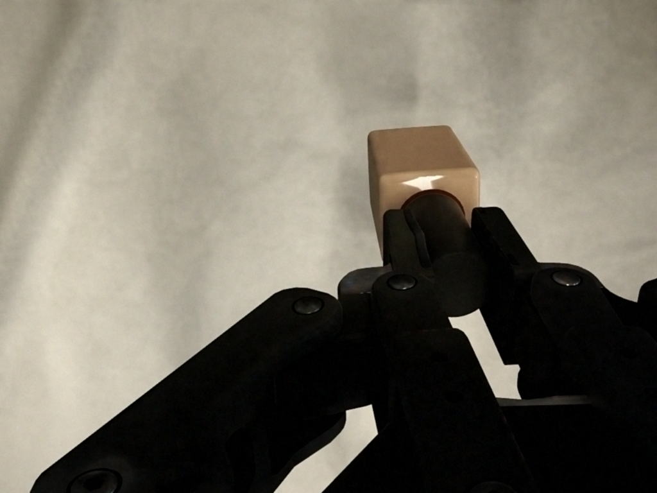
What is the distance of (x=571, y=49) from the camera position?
0.26 metres

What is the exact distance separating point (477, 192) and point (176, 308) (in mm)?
159

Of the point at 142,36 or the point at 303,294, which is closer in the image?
the point at 303,294

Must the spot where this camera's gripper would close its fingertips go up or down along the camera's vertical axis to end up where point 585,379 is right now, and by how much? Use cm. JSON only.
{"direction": "down", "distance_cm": 2.0}

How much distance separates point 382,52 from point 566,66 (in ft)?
0.23

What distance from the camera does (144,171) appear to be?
27.0cm

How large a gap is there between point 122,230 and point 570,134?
0.599ft

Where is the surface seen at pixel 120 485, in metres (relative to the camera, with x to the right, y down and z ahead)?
(-0.025, 0.029, 0.084)

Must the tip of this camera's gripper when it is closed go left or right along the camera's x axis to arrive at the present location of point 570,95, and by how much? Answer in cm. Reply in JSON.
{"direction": "right", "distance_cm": 6.6}

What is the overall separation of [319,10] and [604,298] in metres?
0.17

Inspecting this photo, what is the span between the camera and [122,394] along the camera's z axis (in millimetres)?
312

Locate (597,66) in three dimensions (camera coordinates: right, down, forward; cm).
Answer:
(10.2, -6.8, 26.5)

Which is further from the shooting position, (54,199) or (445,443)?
(54,199)

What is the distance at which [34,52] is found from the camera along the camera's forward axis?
246 millimetres

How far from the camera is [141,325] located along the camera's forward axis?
0.980 ft

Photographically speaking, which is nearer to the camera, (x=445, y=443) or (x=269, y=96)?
(x=445, y=443)

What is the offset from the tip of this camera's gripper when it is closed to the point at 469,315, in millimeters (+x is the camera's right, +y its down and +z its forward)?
(35, 31, 135)

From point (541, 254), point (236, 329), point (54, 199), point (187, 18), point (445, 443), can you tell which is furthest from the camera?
point (541, 254)

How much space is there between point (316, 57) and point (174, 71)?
0.172ft

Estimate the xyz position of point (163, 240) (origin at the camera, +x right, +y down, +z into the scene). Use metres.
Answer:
(-0.067, -0.002, 0.282)

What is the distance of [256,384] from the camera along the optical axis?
105mm

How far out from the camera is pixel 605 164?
28.0 centimetres

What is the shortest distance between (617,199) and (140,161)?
19.4 cm

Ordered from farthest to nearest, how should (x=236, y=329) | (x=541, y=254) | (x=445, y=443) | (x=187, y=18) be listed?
(x=541, y=254), (x=187, y=18), (x=236, y=329), (x=445, y=443)

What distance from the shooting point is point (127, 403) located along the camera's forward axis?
12.37 inches

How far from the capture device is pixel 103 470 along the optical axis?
0.281 ft

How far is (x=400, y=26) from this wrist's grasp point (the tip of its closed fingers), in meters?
0.11
